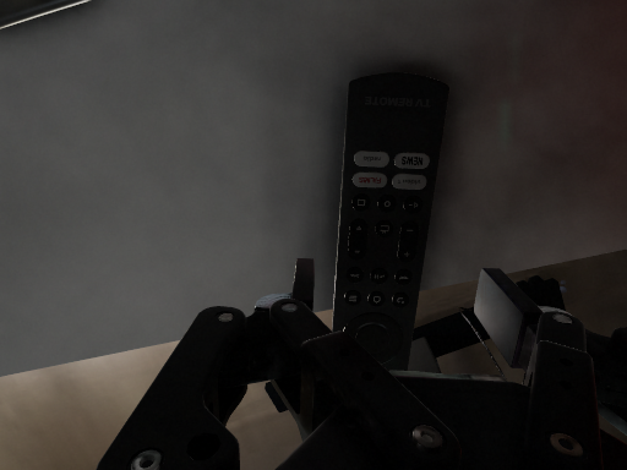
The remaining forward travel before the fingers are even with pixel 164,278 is 2.0 cm.
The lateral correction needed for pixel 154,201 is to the left.
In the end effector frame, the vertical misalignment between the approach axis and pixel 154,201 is 2.7 cm up.
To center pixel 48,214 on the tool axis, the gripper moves 16.0 cm left and 2.1 cm up.
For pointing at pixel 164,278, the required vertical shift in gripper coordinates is down.
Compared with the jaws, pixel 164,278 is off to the left.
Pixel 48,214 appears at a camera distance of 18.7 cm.
